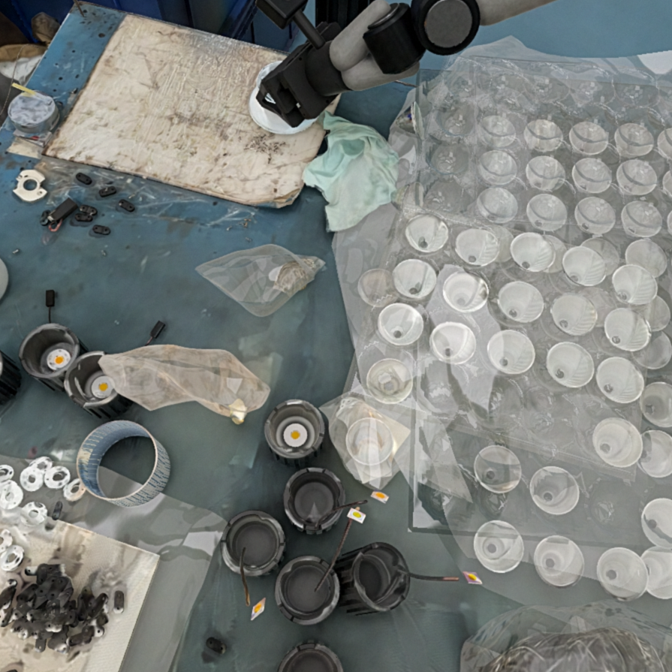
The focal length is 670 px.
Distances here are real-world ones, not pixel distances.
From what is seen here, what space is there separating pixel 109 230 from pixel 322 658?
0.536 m

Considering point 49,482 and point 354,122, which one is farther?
point 354,122

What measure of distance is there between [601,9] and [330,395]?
1.733m

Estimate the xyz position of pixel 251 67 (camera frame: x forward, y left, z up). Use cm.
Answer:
(91.2, 11.6, 36.5)

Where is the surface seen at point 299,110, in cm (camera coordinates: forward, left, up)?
(80.1, 4.4, 26.9)

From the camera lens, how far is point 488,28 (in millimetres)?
1892

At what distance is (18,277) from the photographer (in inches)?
31.38

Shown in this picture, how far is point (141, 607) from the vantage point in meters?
0.664

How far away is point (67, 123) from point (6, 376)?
1.163 ft

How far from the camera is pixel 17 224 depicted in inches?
32.34

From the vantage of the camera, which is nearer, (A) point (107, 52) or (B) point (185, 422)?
(B) point (185, 422)

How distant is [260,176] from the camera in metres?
0.852

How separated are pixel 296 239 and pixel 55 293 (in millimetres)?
290

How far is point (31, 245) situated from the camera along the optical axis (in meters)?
0.812

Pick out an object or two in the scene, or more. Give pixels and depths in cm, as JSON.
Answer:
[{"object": "work board", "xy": [133, 114], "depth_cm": 87.9}]

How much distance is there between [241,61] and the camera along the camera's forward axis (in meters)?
0.916

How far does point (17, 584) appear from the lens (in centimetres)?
67.0

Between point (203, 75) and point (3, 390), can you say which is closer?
point (3, 390)
